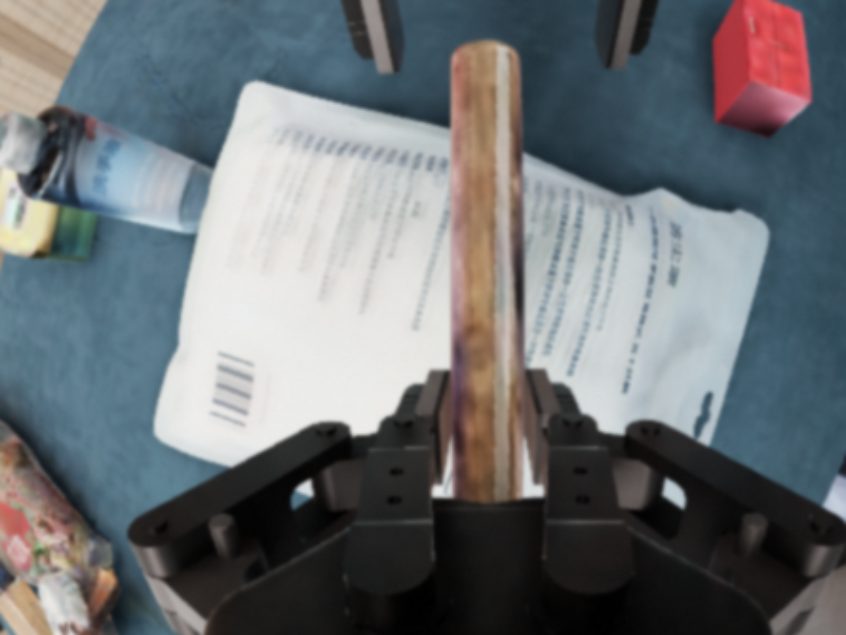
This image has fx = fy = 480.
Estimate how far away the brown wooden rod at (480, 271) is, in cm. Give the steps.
True size ≈ 2.3 cm
Opposite edges: (450, 271), (524, 271)
Size in the image = 524 - 450 = 74 px
Distance = focal length × true size / size in the image = 480 × 2.3 / 74 = 14.9 cm
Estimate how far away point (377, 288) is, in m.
0.23
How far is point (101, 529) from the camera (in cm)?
28.8
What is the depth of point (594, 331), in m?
0.23
